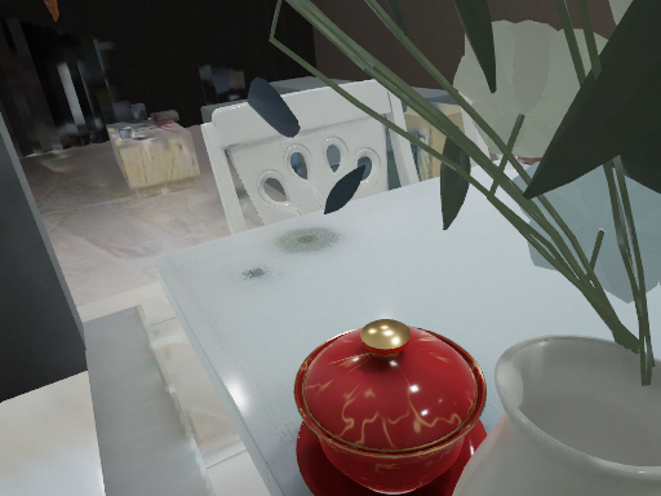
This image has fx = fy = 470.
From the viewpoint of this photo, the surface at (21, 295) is 146.5 centimeters away.
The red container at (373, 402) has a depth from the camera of 24.1 centimeters.
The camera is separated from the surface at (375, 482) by 25.0 centimeters.
